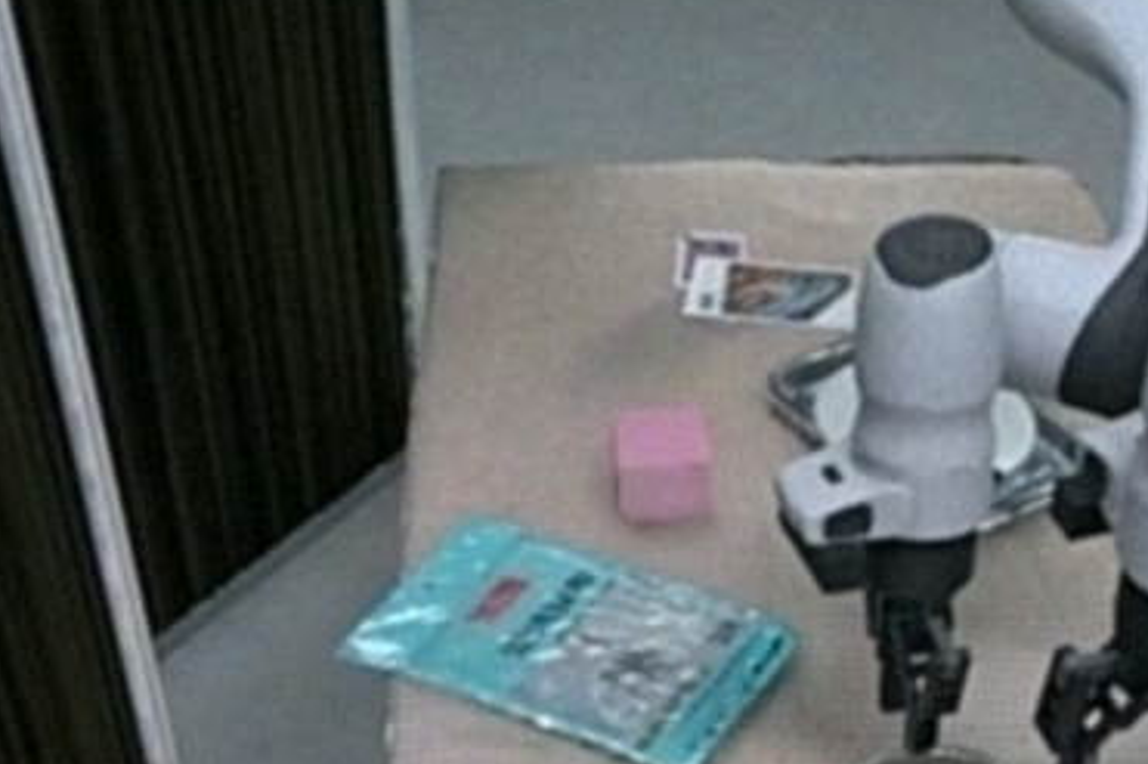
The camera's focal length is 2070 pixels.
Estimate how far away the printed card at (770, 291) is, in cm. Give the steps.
Actual size: about 14.7 cm
Edge pixels: (690, 284), (853, 300)
Size in pixels = sqrt((853 - 690)^2 + (300 - 284)^2) = 164 px
Depth = focal length * actual size / size in pixels = 2070 * 14.7 / 164 = 185.5 cm
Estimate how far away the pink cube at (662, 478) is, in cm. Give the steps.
Actual size: about 8.9 cm
Edge pixels: (659, 408), (664, 519)
Size in pixels = sqrt((664 - 659)^2 + (519 - 408)^2) = 111 px
Depth = focal length * actual size / size in pixels = 2070 * 8.9 / 111 = 166.0 cm
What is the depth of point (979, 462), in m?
1.23
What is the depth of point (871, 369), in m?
1.20
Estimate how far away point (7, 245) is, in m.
1.21
